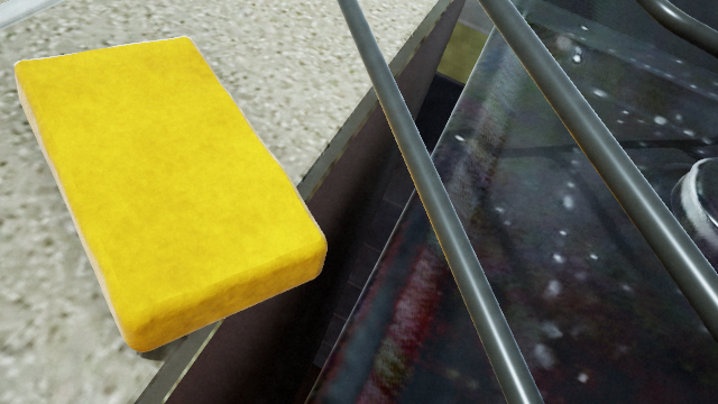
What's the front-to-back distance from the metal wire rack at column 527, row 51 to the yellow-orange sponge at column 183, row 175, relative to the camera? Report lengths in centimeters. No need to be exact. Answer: 5
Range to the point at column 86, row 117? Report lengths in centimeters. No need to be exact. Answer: 18
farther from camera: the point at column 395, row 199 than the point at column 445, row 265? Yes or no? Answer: Yes
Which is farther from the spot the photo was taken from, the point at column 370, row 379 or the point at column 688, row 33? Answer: point at column 370, row 379
